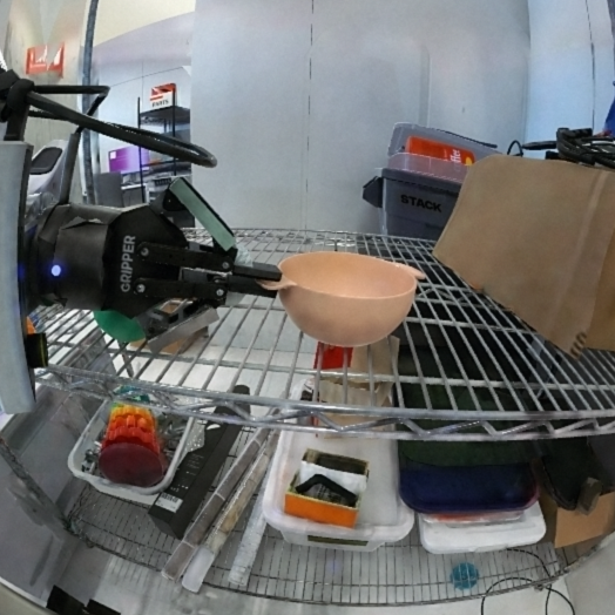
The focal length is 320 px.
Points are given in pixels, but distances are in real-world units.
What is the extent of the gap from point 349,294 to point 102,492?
0.858m

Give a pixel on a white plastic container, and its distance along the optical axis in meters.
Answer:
[534,521], 0.429 meters

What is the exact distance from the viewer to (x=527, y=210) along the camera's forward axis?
0.325 m

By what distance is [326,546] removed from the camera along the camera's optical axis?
556mm

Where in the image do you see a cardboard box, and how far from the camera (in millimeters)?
[534,244], 301 millimeters

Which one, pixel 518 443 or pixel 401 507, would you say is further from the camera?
pixel 518 443

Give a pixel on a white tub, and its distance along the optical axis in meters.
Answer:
(363, 547), 0.535 meters

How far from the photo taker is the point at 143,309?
0.209 m

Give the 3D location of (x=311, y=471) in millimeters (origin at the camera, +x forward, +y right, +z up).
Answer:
(520, 7, -294)

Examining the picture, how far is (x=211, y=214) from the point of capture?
0.194 metres

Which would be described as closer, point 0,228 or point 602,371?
point 0,228

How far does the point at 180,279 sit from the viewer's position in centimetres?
21.2

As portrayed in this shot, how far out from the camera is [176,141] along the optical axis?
8.02 inches

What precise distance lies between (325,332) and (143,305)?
0.136 meters

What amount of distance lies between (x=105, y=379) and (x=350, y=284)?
0.249 meters

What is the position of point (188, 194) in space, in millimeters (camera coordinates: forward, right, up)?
(183, -74, 73)

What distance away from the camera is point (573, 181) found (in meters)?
0.248

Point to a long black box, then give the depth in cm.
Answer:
(197, 474), 62.7 cm

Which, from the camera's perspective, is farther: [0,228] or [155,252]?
[155,252]

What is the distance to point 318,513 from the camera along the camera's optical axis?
468 mm

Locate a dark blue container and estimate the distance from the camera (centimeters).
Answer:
(506, 492), 45.5 centimeters

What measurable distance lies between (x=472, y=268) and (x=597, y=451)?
25.77 inches

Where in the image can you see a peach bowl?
(351,308)
